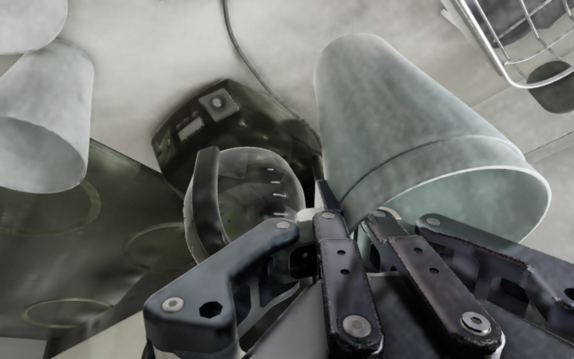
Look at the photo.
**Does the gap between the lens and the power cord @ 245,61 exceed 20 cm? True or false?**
True

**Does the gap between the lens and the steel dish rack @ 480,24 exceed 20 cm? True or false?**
True

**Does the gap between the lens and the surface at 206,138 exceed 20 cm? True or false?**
True

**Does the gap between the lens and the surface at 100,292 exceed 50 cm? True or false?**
True

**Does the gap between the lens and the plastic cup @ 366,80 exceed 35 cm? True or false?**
False

